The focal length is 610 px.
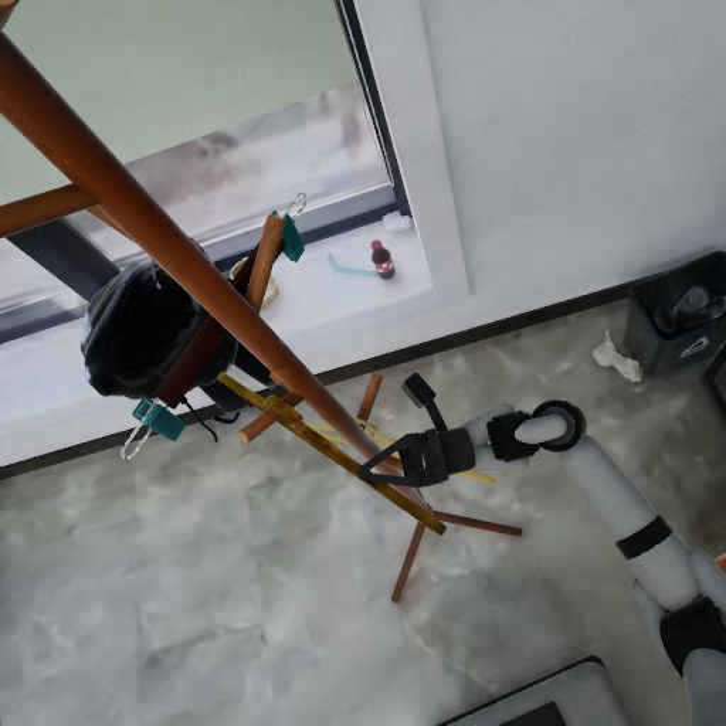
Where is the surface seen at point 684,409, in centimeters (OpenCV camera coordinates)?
(90.3, 13.0, 172.3)

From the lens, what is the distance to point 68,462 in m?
2.143

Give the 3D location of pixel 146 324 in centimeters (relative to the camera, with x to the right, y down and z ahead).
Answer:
(-50.0, -9.0, 141.8)

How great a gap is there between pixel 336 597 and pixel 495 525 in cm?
49.8

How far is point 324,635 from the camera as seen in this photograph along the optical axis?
5.620 ft

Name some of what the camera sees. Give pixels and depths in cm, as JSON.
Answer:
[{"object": "brown wooden coat stand", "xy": [92, 158], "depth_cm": 38.0}, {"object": "dark wood trouser hanger", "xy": [155, 419], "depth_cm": 55.3}, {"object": "gold clothes hanger", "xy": [287, 414], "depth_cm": 70.3}, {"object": "white crumpled paper", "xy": [599, 353], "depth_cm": 181.9}]

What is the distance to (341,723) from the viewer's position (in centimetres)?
161.5

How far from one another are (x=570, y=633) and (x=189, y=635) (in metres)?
1.074

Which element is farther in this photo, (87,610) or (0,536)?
(0,536)

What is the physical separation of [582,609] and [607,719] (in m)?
0.296

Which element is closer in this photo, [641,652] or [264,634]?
[641,652]

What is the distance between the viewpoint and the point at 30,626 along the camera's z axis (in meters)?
1.935

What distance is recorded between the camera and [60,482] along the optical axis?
6.953 feet

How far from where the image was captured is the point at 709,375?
5.580ft

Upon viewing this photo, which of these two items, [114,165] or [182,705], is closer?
[114,165]

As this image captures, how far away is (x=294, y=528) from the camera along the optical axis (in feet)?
6.090

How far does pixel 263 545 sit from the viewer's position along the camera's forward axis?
1.859 metres

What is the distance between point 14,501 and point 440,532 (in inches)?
75.30
